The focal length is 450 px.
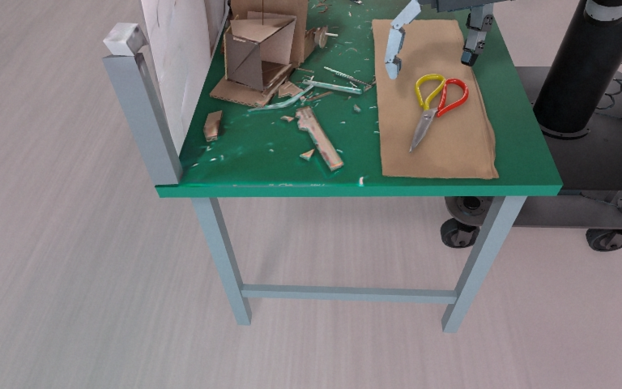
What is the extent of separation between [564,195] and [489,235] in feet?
1.990

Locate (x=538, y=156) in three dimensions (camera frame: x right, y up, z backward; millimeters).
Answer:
(425, 70, -836)

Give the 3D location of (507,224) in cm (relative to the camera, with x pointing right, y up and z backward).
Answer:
(41.2, -6.2, -93.9)

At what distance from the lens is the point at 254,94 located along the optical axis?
3.191ft

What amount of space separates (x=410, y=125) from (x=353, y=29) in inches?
15.40

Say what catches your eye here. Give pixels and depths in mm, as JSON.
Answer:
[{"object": "scissors", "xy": [428, 117], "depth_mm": 889}, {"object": "long thin strip", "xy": [346, 88], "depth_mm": 972}, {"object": "brown cardboard model", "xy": [268, 34], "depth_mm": 883}, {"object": "cardboard block", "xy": [216, 117], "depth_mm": 923}, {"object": "long brown cardboard strip", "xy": [304, 121], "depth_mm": 913}]

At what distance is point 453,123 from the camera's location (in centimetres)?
89.3

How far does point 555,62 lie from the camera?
4.095ft

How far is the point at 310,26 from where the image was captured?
1.165 metres

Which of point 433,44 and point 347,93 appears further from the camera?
point 433,44

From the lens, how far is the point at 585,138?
132.9 centimetres

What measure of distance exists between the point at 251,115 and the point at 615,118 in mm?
1150

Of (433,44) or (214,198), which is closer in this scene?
(214,198)

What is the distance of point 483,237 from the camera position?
3.281ft

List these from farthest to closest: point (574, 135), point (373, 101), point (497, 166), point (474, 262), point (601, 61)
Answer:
point (574, 135) > point (601, 61) > point (474, 262) > point (373, 101) > point (497, 166)

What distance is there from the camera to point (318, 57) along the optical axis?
1.070 metres

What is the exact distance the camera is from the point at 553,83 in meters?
1.262

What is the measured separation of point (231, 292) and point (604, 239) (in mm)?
1209
